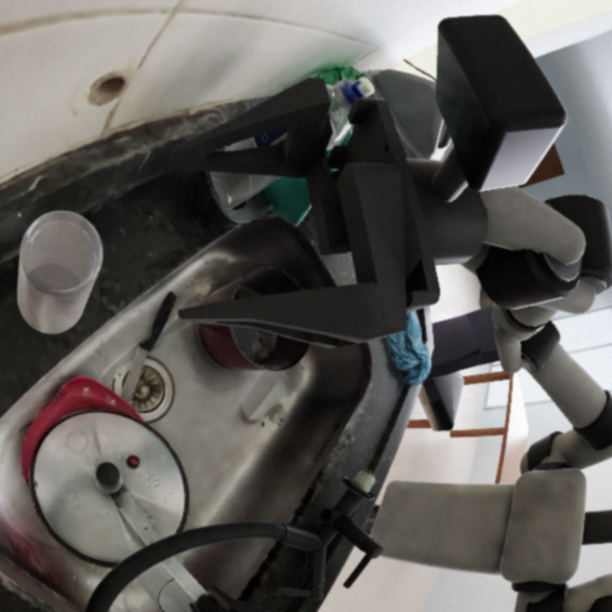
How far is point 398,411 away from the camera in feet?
1.827

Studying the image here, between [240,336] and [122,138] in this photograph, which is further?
[240,336]

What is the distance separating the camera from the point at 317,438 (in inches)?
19.85

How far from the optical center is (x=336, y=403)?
1.828ft

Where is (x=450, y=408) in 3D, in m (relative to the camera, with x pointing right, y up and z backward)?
(0.835, -0.588, -1.795)

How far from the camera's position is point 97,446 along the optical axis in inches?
12.79

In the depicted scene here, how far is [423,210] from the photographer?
138 mm

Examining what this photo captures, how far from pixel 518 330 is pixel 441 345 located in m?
1.452

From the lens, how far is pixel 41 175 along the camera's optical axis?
17.1 cm

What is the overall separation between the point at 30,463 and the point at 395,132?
46.1 cm

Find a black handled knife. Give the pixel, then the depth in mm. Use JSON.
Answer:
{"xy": [132, 380], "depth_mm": 413}

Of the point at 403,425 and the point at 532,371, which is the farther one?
the point at 403,425

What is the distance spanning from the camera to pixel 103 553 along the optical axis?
25.4 cm

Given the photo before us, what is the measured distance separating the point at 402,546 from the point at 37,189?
2.382ft

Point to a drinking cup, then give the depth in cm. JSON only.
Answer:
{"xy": [51, 305], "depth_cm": 15.4}

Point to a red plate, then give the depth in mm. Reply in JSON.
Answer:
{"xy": [92, 398], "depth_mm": 360}

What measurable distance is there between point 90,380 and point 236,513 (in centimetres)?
27.6

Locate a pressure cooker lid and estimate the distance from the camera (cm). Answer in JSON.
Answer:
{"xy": [123, 490], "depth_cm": 30.4}

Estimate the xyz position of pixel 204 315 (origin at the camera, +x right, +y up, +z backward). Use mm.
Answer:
(-39, -4, -129)

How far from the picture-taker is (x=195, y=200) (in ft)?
1.116

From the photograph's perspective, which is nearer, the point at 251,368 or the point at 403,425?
the point at 251,368
